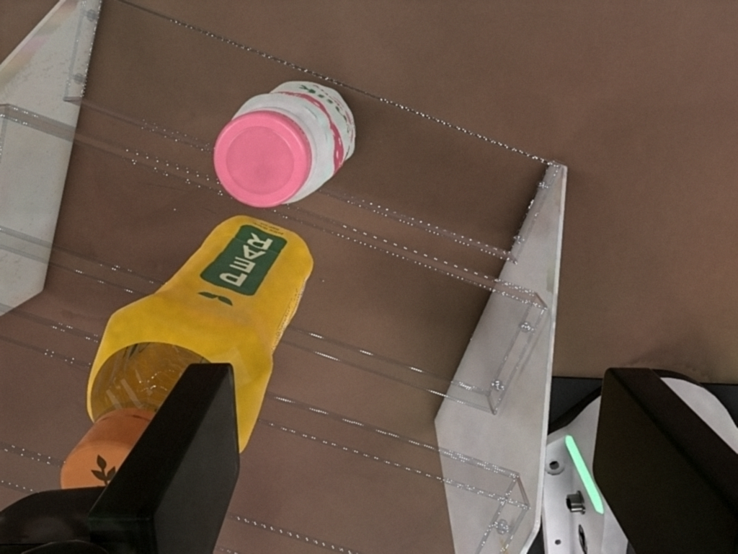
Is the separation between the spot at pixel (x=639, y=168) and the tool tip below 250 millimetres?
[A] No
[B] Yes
A
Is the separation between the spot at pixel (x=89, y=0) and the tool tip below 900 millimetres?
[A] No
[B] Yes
B
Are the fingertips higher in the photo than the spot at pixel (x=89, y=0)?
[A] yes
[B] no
B
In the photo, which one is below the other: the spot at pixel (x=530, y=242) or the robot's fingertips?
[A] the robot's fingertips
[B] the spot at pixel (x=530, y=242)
A
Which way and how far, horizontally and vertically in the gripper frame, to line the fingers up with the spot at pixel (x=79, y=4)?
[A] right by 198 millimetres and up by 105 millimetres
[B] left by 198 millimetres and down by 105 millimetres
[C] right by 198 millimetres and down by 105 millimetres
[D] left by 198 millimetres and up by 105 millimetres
D
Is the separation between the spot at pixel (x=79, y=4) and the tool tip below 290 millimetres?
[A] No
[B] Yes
A
